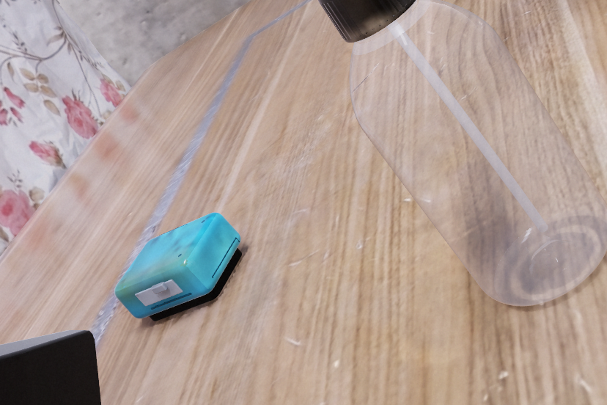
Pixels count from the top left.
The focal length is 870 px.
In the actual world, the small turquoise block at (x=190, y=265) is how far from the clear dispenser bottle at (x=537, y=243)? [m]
approximately 0.254 metres

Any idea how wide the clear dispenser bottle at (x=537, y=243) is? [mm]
approximately 57 millimetres

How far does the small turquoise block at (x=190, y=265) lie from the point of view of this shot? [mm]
approximately 494 millimetres

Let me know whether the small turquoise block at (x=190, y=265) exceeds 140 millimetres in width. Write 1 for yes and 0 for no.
0

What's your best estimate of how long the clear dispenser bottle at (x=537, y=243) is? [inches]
approximately 4.6 inches

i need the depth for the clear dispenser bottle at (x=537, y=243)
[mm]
approximately 312 millimetres

